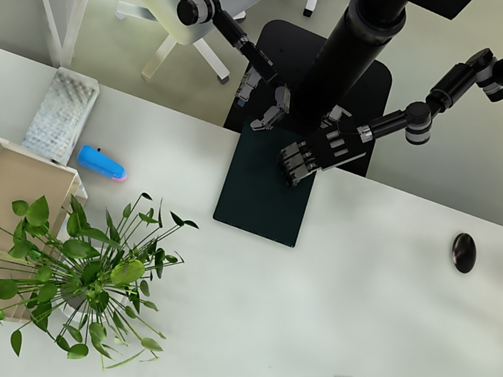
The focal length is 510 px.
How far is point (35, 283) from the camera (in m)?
1.056
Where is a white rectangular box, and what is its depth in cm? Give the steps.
Location: (66, 124)
Edges: (40, 104), (84, 125)
Apparent span = sqrt((84 - 40)^2 + (125 - 104)^2) = 49 px
Real span: about 12.3 cm
Distance from the camera = focal length * real span / apparent span = 510 * 12.3 / 49 = 128.0 cm
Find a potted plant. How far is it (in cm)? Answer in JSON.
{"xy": [98, 285], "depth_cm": 100.5}
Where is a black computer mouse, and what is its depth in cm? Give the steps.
Location: (464, 254)
Edges: (463, 232), (463, 273)
Apparent span = 273 - 232 = 41 px
Real span: about 12.0 cm
Distance from the camera = focal length * real span / apparent span = 510 * 12.0 / 41 = 149.3 cm
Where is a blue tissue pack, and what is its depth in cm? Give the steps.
Location: (96, 158)
Edges: (79, 152), (127, 176)
Apparent span = sqrt((127 - 79)^2 + (176 - 152)^2) = 54 px
Real span: about 13.6 cm
Distance from the camera = focal length * real span / apparent span = 510 * 13.6 / 54 = 128.4 cm
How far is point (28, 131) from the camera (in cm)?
131.7
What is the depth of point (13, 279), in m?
0.971
